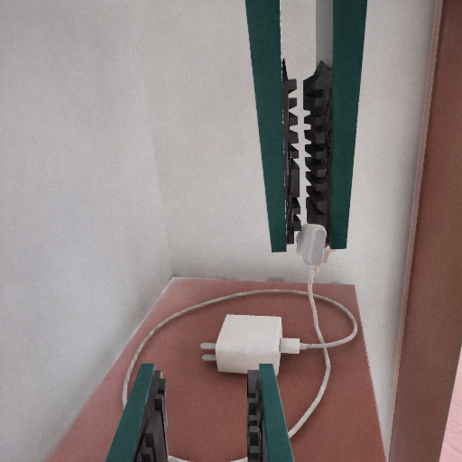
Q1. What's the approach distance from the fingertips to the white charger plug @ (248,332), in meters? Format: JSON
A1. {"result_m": 0.174}

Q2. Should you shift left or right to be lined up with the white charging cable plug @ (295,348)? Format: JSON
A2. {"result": "right"}

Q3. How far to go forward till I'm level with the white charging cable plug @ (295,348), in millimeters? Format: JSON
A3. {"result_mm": 163}

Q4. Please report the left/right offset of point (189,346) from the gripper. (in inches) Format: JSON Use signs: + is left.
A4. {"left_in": 1.3}

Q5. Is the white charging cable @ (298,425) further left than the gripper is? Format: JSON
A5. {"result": false}

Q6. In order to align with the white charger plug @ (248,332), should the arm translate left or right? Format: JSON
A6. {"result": "right"}

